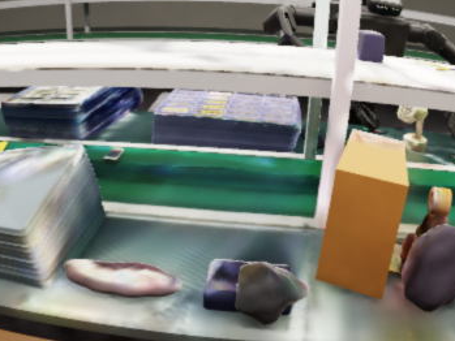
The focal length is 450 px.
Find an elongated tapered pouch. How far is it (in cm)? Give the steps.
Pixel: (134, 283)
Edge pixels: (66, 276), (181, 282)
Size in pixels = sqrt((181 - 66)^2 + (282 - 276)^2) = 115 px
True size: about 25.3 cm
Depth = focal length * true size / size in pixels = 450 * 25.3 / 115 = 99.0 cm
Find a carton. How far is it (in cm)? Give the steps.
Pixel: (346, 251)
Edge pixels: (328, 206), (400, 220)
Size in pixels = sqrt((400 - 328)^2 + (220 - 206)^2) = 73 px
True size: about 14.5 cm
Depth = focal length * true size / size in pixels = 450 * 14.5 / 73 = 89.4 cm
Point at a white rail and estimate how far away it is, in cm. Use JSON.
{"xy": [234, 152], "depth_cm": 157.8}
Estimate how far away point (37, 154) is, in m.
1.101
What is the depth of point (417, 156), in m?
1.620
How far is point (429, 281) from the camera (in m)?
0.851
